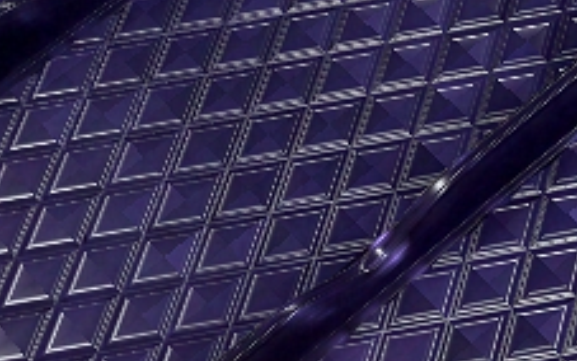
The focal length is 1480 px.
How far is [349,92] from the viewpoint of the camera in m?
0.273

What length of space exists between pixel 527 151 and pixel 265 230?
0.048 metres

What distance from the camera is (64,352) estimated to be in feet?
0.835

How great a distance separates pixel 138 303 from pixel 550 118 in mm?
78

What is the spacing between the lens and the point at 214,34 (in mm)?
281

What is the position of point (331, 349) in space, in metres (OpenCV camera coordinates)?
(0.007, 0.029, 0.251)

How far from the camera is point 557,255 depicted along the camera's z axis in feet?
0.838

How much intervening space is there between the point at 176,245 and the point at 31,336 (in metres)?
0.029

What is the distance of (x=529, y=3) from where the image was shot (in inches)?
10.98

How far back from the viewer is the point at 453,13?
0.918 ft

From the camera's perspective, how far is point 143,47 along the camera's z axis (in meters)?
0.280

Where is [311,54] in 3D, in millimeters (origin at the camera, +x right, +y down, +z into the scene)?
(4, -23, 278)

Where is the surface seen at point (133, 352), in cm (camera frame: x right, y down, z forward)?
(-2.6, 2.9, 25.4)

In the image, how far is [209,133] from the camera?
27.1 cm

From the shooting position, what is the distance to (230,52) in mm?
279
